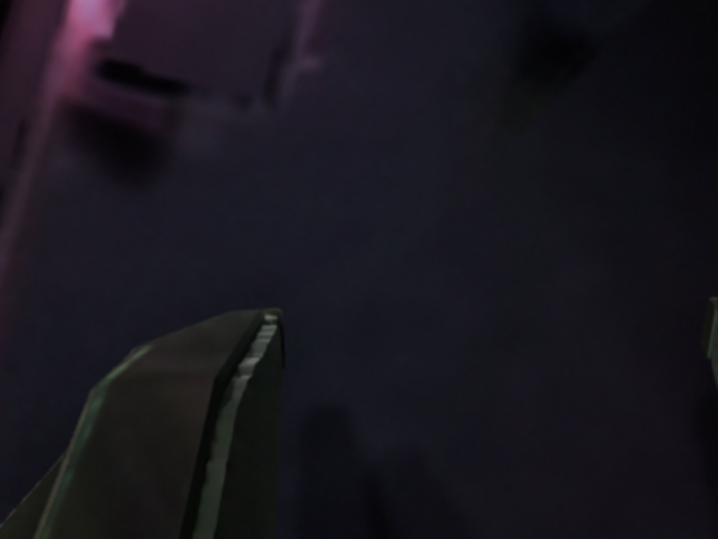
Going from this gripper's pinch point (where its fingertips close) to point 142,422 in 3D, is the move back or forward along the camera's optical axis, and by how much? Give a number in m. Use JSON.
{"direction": "back", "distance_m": 0.036}

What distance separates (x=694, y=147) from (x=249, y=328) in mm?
60

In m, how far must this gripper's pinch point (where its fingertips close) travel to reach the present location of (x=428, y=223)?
0.023

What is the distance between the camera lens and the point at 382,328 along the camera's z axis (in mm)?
105

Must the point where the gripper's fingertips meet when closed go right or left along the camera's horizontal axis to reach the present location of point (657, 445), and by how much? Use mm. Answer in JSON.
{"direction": "right", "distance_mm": 20}

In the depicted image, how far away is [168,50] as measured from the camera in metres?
0.107

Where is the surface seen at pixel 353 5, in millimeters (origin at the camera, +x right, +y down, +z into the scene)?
(-1, -30, 107)

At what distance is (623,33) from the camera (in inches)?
4.19

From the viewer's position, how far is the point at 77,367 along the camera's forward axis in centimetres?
10.5

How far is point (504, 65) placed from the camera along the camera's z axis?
0.349 feet

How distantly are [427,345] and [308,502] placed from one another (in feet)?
0.072

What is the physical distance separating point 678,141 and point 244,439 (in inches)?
2.77

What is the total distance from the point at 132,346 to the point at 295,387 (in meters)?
0.019

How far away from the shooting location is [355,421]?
4.13 inches

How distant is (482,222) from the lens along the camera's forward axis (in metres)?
0.106

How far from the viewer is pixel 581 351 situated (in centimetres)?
10.5

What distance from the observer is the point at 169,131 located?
0.349ft

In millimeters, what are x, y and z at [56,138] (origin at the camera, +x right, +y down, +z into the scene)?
(-34, -15, 106)

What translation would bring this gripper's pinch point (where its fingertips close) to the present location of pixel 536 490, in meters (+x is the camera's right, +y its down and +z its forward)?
(0.007, 0.018, 0.018)

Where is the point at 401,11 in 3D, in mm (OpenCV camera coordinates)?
(5, -29, 107)

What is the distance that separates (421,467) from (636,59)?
0.170 ft
